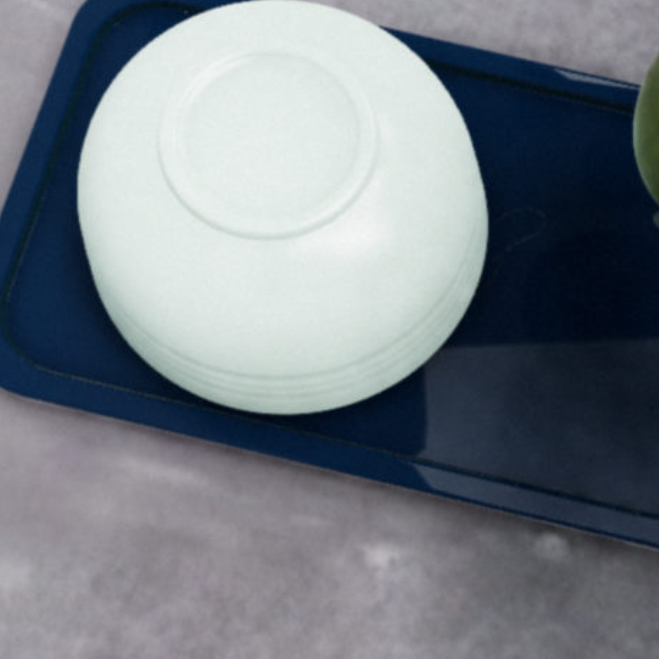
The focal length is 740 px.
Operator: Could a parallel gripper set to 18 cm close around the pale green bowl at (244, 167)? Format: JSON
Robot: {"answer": true}
